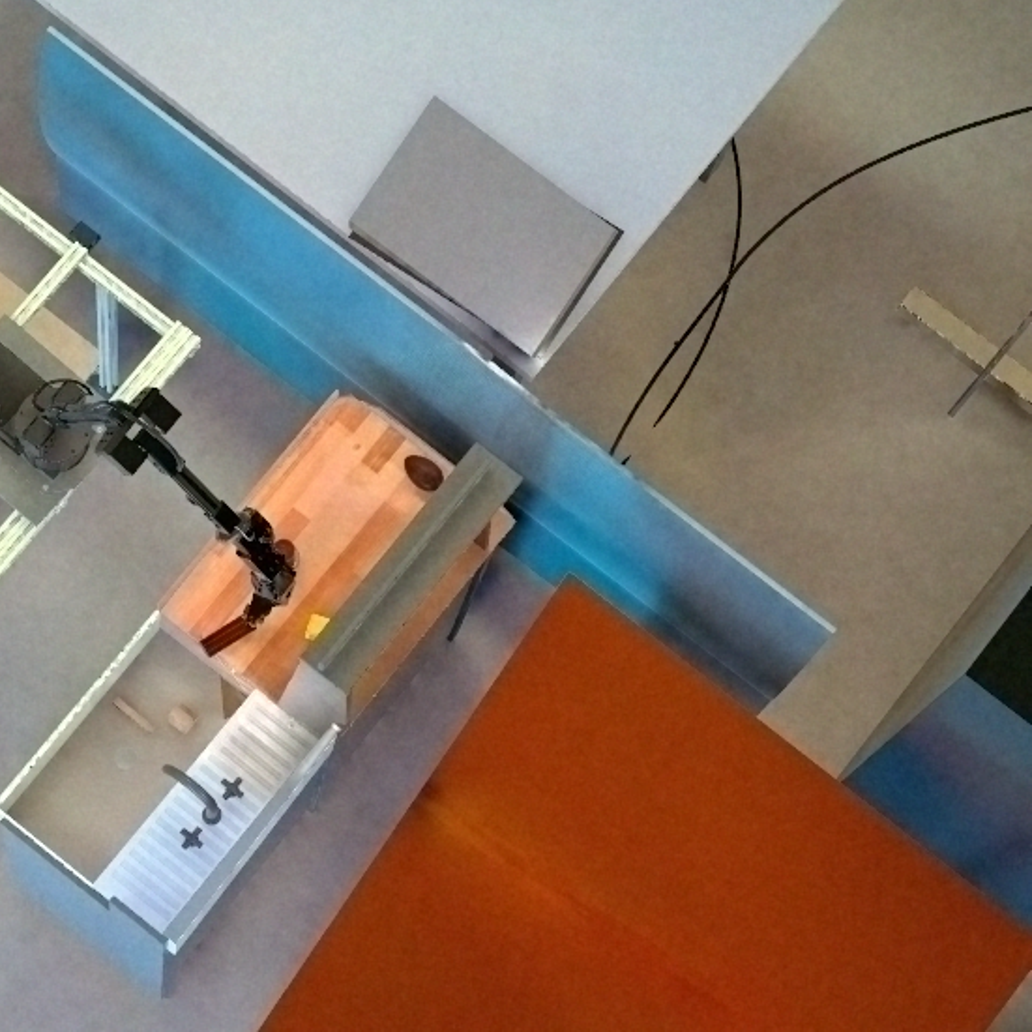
Prompt: Report the longest visible dimension of the laptop.
A. 1.8ft
B. 1.0ft
Response: B

Prompt: need width of the laptop
A. 0.3ft
B. 0.7ft
C. 0.5ft
D. 0.4ft
Response: B

Prompt: depth from camera for the laptop
A. 22.8ft
B. 14.9ft
Response: B

